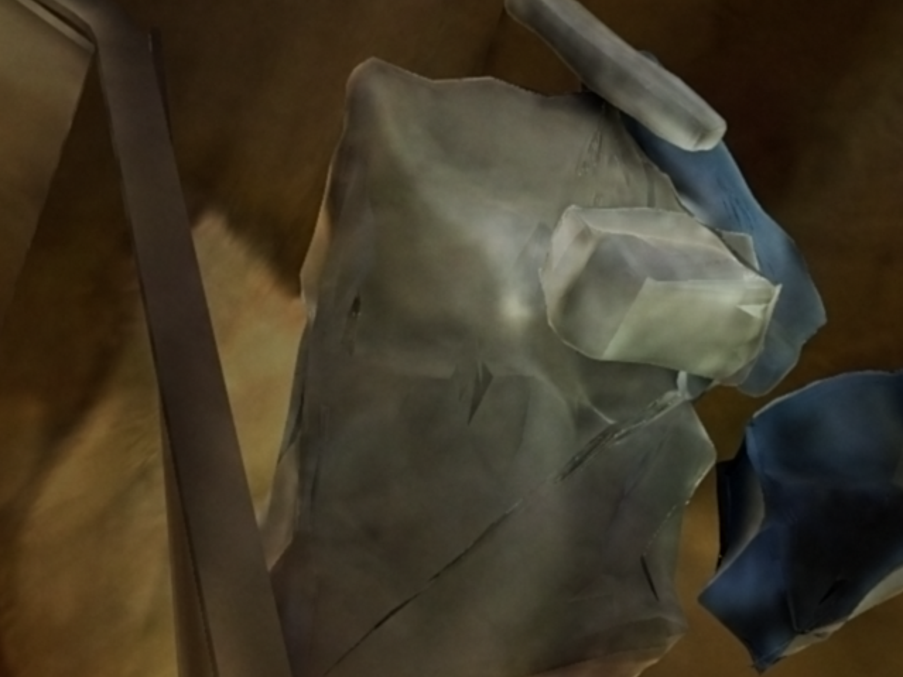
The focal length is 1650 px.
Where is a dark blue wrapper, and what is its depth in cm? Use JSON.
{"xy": [796, 573], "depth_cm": 20.6}
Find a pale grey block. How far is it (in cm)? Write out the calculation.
Location: (622, 298)
Endpoints: (538, 268), (772, 308)
Size in the image = √((772 - 538)² + (308 - 268)²) = 237 px
True size ≈ 3.0 cm
Distance = focal length · true size / size in the image = 1650 · 3.0 / 237 = 20.9 cm
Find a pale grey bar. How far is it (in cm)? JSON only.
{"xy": [697, 125], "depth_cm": 23.7}
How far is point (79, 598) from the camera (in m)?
0.396
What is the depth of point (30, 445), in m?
0.325
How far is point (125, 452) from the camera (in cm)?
35.5
